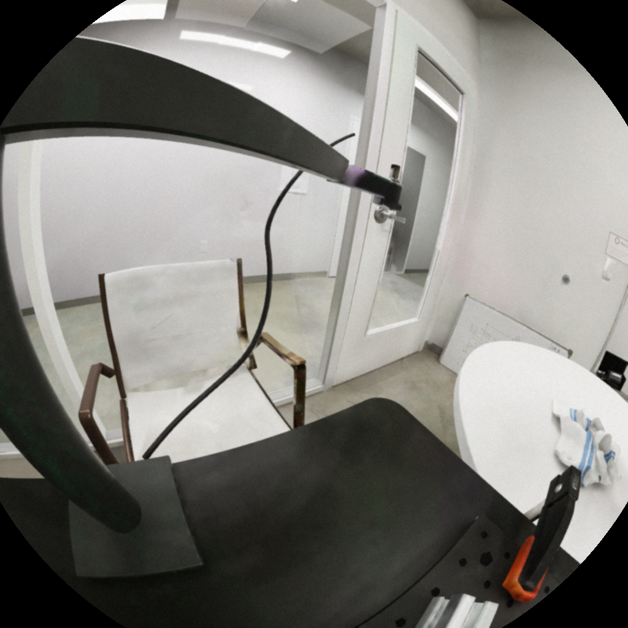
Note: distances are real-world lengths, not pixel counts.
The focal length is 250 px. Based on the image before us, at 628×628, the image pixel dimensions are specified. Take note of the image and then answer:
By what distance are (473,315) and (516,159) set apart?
115.7cm

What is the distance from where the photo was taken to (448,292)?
5.697 feet

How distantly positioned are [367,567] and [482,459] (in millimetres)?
301

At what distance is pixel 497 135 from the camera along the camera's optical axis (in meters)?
1.10

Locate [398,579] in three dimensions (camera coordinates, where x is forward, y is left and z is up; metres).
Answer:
(0.077, -0.047, -0.147)

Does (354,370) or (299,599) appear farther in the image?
(354,370)

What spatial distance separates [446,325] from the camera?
70.28 inches

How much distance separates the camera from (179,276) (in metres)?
0.64

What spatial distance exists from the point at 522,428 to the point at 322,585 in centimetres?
46.3

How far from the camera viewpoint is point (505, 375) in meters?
0.47

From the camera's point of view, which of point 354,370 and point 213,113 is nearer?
point 213,113

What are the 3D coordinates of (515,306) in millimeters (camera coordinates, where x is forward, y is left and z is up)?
(1300, -1336, 51)

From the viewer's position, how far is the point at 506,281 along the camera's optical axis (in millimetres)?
1332

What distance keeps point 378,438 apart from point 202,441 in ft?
1.80

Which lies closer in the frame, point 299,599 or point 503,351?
point 299,599

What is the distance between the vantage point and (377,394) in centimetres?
140.6

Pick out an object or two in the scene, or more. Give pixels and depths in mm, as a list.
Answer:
- white towel (570, 438): 259 mm
- white chair (168, 325): 647 mm

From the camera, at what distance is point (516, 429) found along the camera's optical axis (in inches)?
12.62
